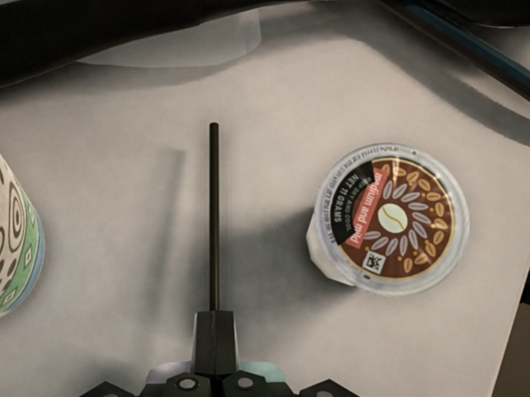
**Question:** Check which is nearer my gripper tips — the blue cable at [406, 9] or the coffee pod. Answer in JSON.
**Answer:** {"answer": "coffee pod"}

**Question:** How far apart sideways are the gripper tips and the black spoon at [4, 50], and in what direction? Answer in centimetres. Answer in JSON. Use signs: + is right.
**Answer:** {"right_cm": -7.7}

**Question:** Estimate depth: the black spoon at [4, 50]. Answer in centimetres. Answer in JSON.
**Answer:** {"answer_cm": 19.6}

